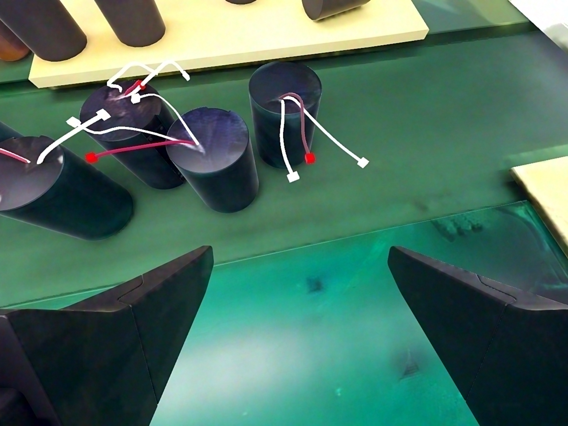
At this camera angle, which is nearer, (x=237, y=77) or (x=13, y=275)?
(x=13, y=275)

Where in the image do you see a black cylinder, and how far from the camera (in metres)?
(211, 143), 0.201 metres

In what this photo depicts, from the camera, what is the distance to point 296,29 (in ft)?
1.176

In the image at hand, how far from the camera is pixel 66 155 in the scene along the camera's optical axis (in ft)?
0.650

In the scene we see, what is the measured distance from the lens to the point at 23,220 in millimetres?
195

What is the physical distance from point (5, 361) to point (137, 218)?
0.283 metres

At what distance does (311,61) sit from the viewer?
15.18 inches

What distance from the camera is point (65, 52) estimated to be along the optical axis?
317mm

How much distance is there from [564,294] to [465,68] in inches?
14.55

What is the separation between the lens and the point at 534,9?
39.5 centimetres

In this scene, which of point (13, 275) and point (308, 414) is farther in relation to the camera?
point (13, 275)

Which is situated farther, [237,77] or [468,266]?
[237,77]

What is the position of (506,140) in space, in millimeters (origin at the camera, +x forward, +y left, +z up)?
(334, -332, 108)

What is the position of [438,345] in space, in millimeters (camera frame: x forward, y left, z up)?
(79, -55, -47)

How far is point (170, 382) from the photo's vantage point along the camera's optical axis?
20.5 centimetres

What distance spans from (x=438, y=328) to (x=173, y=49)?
445 millimetres

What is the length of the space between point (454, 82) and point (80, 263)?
0.603 m

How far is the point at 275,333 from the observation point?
220 millimetres
